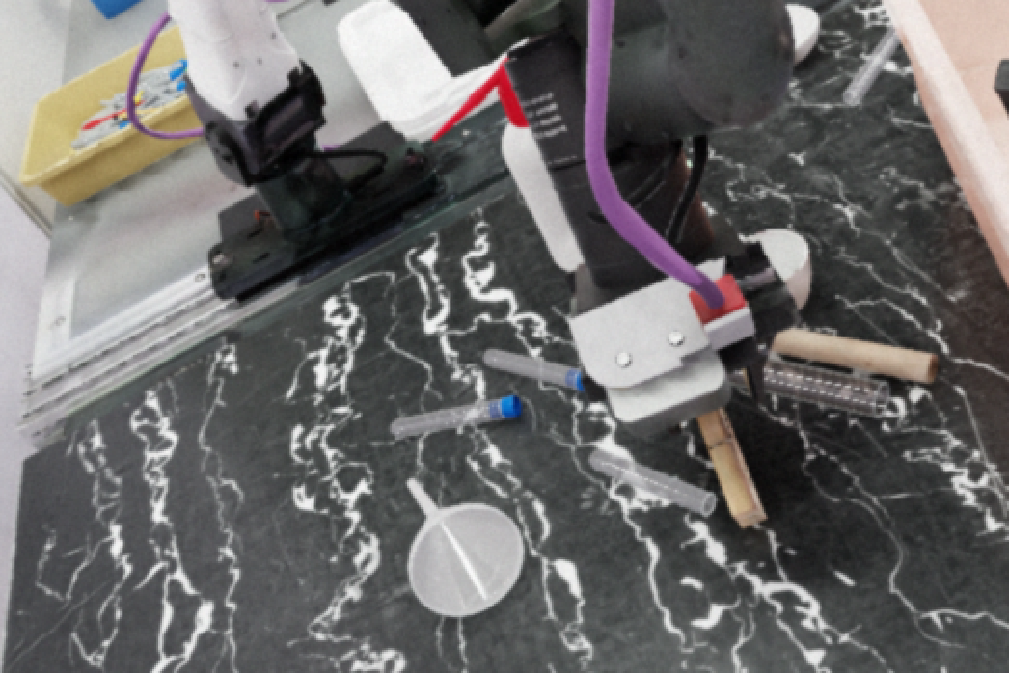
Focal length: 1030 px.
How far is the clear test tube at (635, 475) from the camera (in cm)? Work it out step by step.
True size ~ 7.3 cm
Opposite edges: (590, 457), (715, 507)
Size in pixels = sqrt((715 - 590)**2 + (507 - 457)**2) = 135 px
Depth = focal length * true size / size in pixels = 1030 * 7.3 / 135 = 55.7 cm
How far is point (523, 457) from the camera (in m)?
0.588
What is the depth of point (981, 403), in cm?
49.4
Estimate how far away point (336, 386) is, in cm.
70.1
